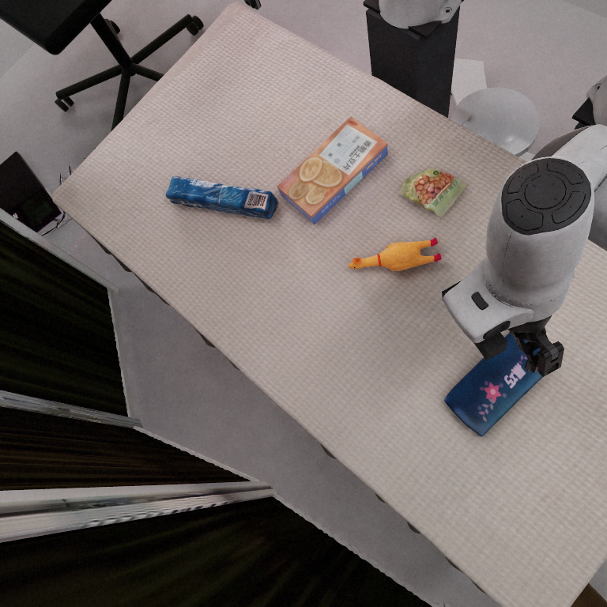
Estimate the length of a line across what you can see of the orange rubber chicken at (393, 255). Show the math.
Physical span ≈ 5.1 cm
Endpoints: (391, 243), (396, 271)
Apparent span = √((396 - 391)² + (271 - 243)²) = 28 px
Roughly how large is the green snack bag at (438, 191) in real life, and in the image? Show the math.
Physical span ≈ 9.5 cm
Endpoints: (410, 176), (455, 201)
Apparent span = √((455 - 410)² + (201 - 176)²) = 51 px
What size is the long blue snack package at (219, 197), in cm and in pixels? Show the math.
Physical span ≈ 21.9 cm
Endpoints: (168, 189), (277, 206)
Apparent span = √((277 - 168)² + (206 - 189)²) = 110 px
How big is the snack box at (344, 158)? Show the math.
Physical span ≈ 20.3 cm
Endpoints: (294, 207), (372, 132)
Apparent span = √((372 - 294)² + (207 - 132)²) = 108 px
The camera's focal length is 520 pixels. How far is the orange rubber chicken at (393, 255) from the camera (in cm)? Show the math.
Depth = focal length × physical span / apparent span = 520 × 5.1 / 28 = 94.7 cm
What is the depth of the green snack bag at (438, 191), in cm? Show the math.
Depth = focal length × physical span / apparent span = 520 × 9.5 / 51 = 96.9 cm
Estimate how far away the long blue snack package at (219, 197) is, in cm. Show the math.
Depth = focal length × physical span / apparent span = 520 × 21.9 / 110 = 103.5 cm
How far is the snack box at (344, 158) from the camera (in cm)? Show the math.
Depth = focal length × physical span / apparent span = 520 × 20.3 / 108 = 97.7 cm
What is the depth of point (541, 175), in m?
0.443
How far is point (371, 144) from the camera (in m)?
0.966
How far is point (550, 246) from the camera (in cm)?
44.0
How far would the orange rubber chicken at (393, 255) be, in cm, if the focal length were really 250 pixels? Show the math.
Depth = focal length × physical span / apparent span = 250 × 5.1 / 28 = 45.5 cm
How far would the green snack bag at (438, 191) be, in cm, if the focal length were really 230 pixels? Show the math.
Depth = focal length × physical span / apparent span = 230 × 9.5 / 51 = 42.8 cm
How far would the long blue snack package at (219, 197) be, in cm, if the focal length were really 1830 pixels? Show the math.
Depth = focal length × physical span / apparent span = 1830 × 21.9 / 110 = 364.3 cm
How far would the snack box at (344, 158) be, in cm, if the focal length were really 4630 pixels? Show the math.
Depth = focal length × physical span / apparent span = 4630 × 20.3 / 108 = 870.3 cm
